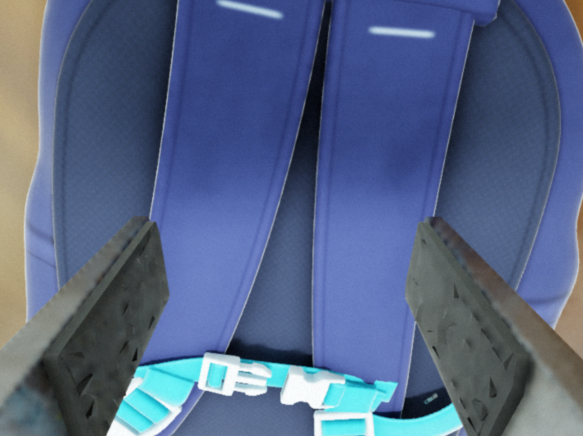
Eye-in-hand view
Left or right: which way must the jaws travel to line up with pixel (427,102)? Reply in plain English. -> In this image, pixel (427,102) sits on the gripper's right.
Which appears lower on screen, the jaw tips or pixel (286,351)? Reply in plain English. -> Pixel (286,351) is lower in the picture.
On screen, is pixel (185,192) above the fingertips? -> Yes.
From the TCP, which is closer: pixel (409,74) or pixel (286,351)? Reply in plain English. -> The hand is nearer to either pixel (409,74) or pixel (286,351), and that one is pixel (409,74).
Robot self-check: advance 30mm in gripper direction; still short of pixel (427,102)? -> Yes
